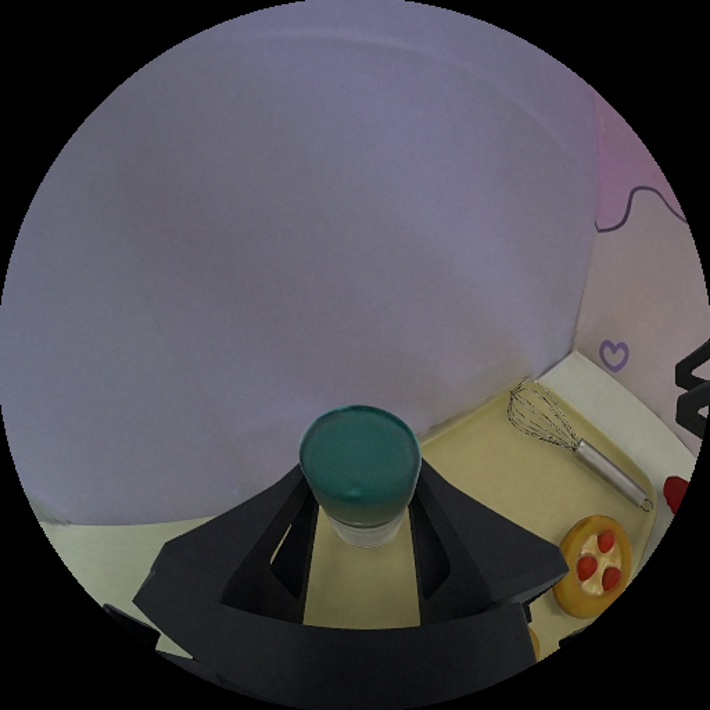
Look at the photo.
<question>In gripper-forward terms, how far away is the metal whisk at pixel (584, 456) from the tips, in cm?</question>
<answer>1.8</answer>
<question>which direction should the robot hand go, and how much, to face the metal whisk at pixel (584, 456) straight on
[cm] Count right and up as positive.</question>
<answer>(+18.3, -4.3)</answer>
